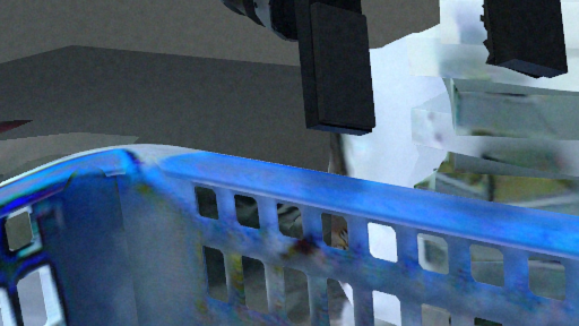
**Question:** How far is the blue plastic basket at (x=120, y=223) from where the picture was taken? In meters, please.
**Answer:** About 0.439 m.

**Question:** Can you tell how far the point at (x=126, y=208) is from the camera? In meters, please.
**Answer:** About 0.437 m.

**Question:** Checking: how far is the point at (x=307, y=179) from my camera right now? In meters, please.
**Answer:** About 0.373 m.

